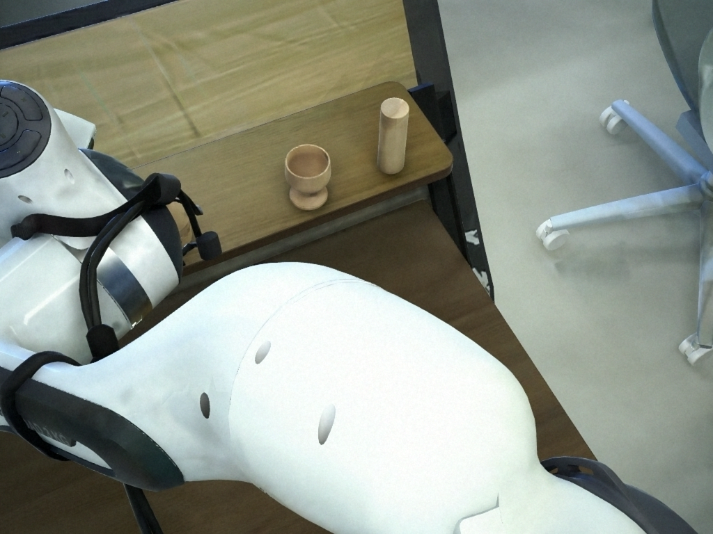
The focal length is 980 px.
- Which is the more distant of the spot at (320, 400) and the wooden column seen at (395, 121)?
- the wooden column seen at (395, 121)
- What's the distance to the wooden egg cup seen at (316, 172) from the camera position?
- 1.042 meters
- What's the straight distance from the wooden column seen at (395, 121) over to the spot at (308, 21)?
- 0.193 meters
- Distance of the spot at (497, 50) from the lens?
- 2.373 meters
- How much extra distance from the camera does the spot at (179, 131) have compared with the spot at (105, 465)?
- 0.583 meters
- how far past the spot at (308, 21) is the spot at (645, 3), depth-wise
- 1.367 meters
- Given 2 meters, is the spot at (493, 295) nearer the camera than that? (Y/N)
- Y
